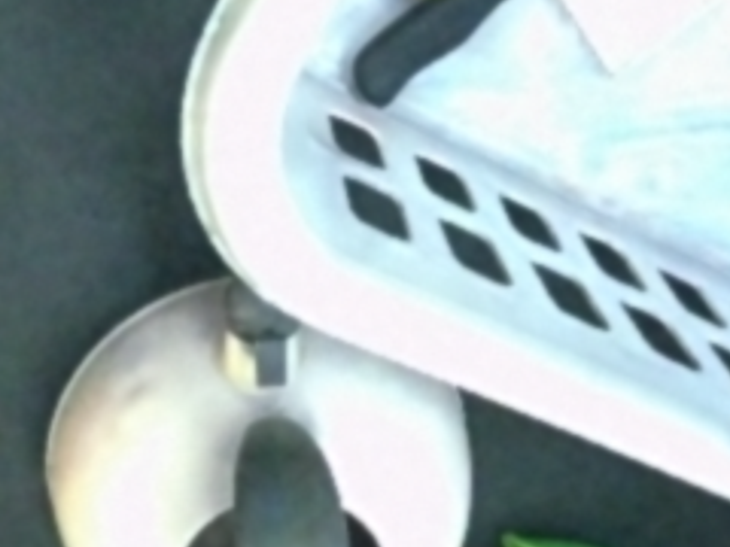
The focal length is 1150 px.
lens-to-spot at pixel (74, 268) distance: 322 millimeters.
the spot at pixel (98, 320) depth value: 330 millimeters.
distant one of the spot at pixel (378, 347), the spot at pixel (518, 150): The spot at pixel (518, 150).
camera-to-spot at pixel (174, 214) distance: 322 millimeters.
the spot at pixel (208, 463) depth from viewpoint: 281 millimeters.
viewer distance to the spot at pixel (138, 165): 315 millimeters.
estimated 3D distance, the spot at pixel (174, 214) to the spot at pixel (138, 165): 18 millimeters.
